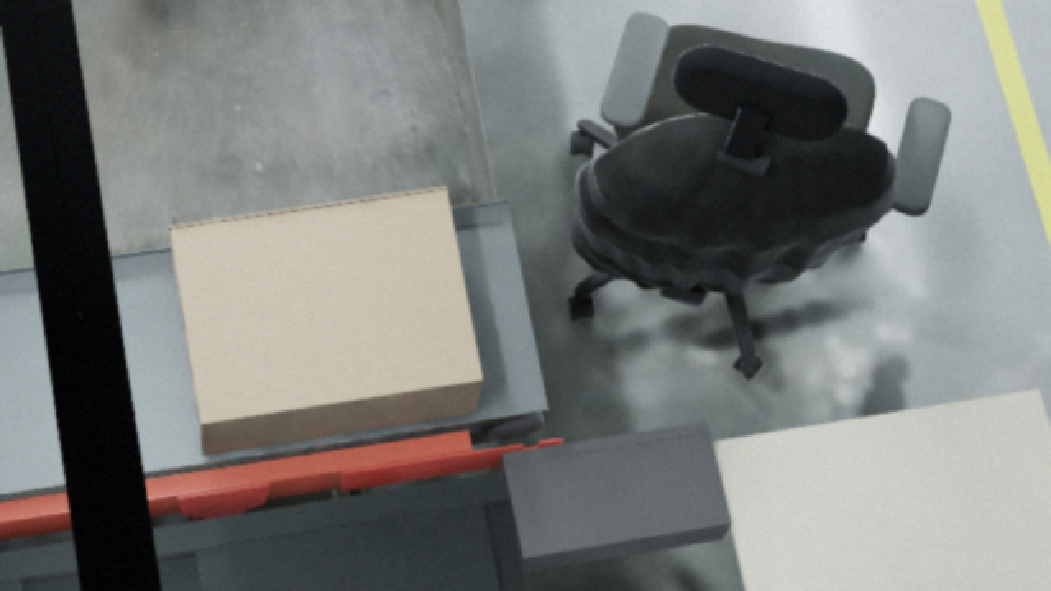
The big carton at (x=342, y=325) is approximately 1.6 feet in width.
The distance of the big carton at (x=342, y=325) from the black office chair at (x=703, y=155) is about 2.3 feet.
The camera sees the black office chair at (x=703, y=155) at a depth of 14.3 feet.
